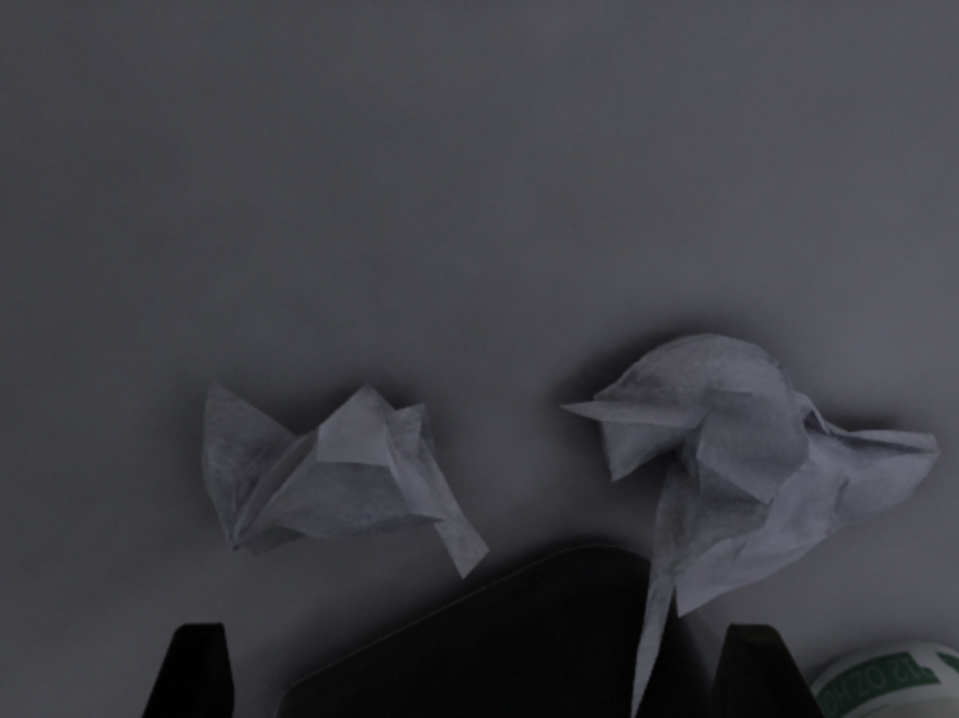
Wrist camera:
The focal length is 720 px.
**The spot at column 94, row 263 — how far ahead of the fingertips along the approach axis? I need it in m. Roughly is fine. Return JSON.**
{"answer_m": 0.08}

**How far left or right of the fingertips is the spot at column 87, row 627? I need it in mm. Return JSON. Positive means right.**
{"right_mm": -133}

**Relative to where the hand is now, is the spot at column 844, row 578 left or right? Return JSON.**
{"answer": "right"}

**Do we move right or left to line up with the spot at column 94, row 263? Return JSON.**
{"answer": "left"}

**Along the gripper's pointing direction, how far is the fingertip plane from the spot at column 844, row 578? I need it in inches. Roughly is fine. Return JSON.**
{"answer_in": 3}

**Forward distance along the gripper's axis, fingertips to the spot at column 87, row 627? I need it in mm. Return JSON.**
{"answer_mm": 92}

